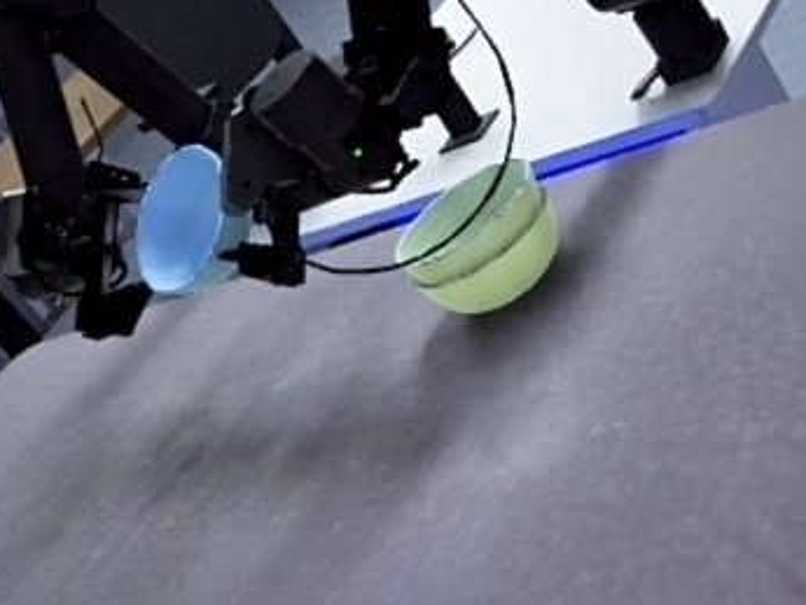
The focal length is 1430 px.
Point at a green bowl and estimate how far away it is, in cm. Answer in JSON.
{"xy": [529, 262], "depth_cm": 113.6}
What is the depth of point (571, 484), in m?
0.920
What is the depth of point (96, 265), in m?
1.362
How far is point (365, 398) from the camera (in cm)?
120.1
